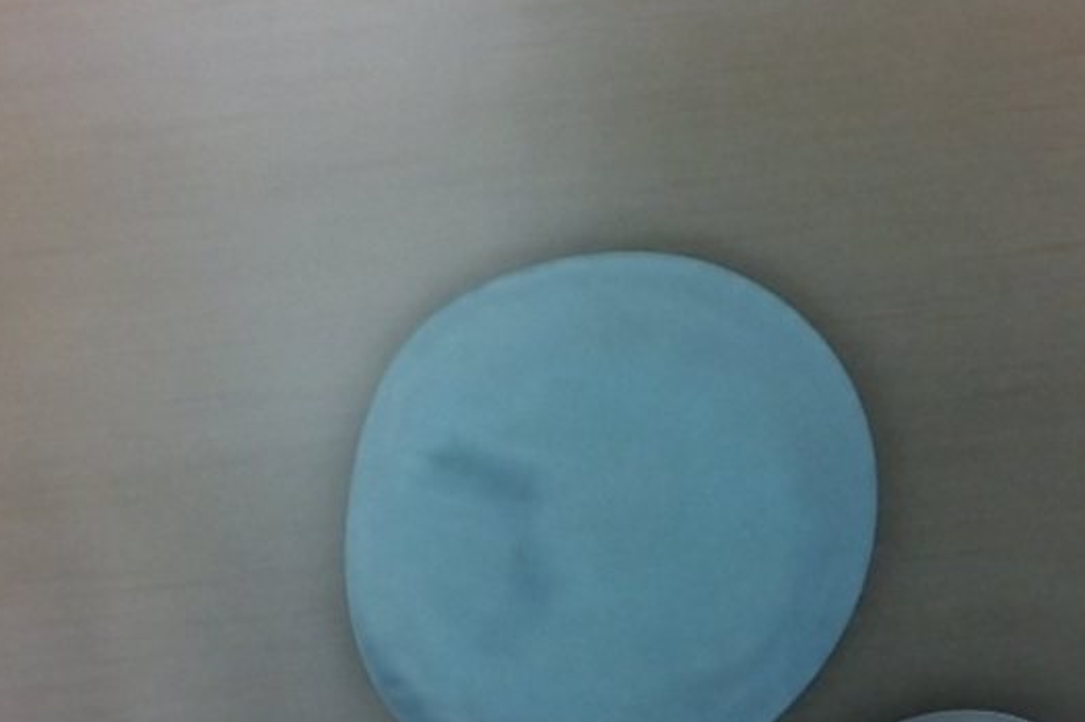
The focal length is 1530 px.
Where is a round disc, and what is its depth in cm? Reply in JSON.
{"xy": [673, 568], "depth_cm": 21.4}
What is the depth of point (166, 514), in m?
0.213
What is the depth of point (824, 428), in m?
0.208
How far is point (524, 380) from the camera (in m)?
0.205
